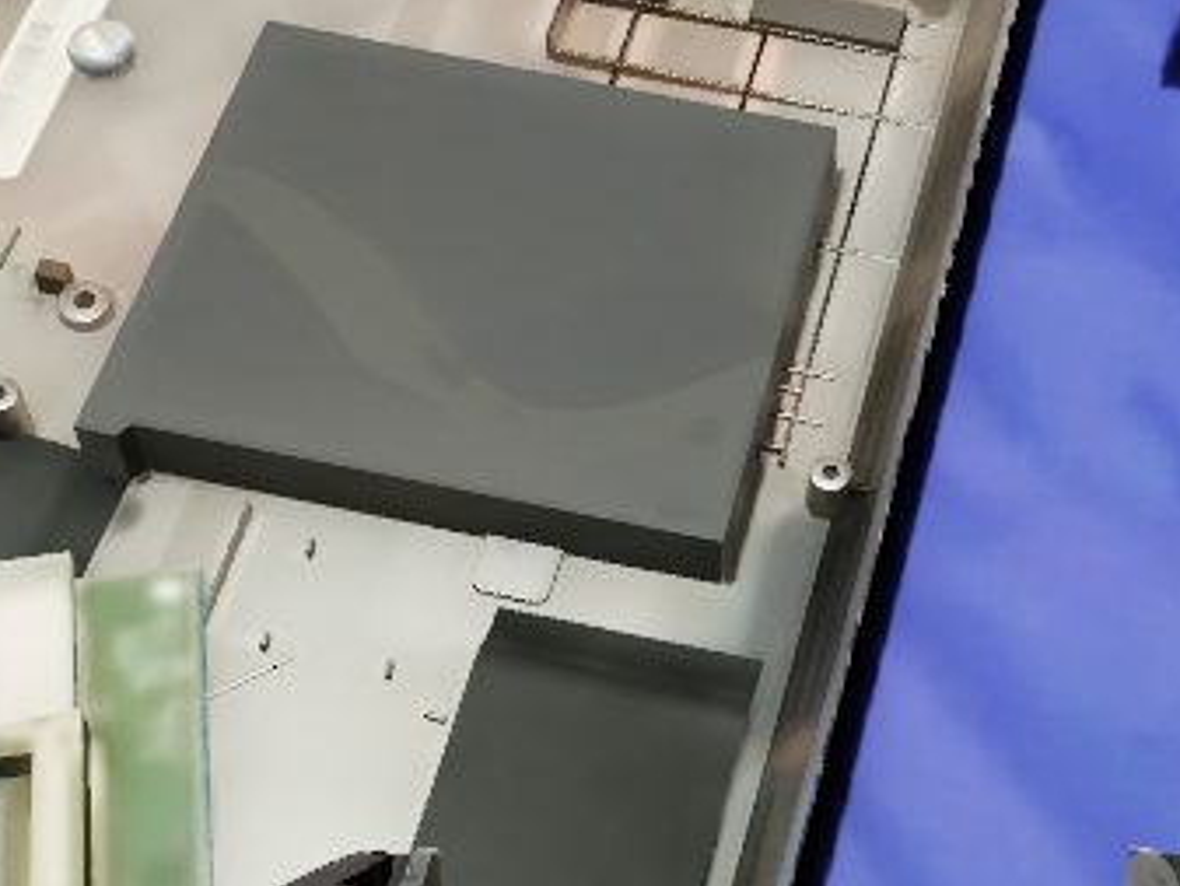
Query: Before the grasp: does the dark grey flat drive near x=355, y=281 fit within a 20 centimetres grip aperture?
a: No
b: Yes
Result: b
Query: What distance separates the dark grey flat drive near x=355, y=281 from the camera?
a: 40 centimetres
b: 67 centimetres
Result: a
